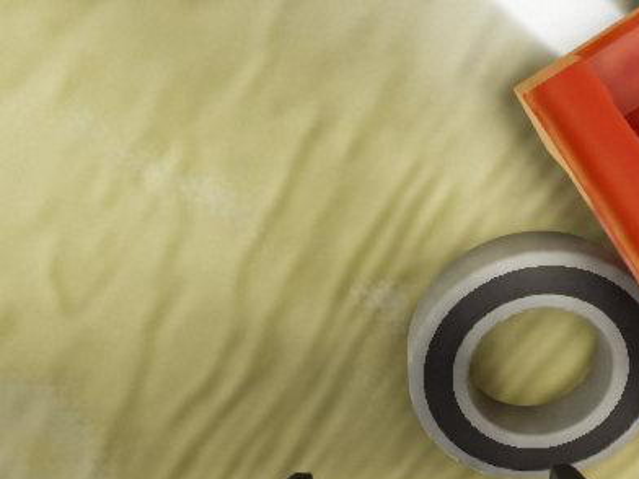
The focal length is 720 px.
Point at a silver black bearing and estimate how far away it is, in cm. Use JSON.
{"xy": [491, 285], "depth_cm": 14.2}
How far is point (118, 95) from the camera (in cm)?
13.7
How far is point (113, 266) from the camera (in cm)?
15.1
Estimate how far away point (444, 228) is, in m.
0.150
